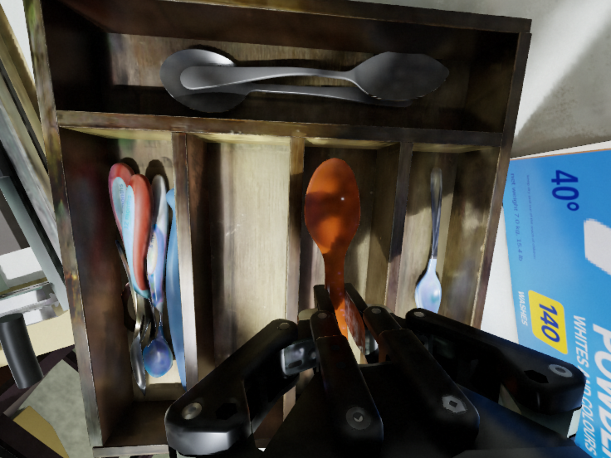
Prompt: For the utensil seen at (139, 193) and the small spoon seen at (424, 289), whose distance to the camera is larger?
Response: small spoon

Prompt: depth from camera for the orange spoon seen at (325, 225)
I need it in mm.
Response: 157

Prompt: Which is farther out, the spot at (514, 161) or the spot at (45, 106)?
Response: spot at (514, 161)

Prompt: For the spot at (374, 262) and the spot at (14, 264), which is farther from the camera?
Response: spot at (14, 264)

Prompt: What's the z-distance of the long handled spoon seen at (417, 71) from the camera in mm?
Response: 194

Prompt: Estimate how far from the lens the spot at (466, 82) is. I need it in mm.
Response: 202

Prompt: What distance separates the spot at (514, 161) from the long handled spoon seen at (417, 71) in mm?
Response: 106

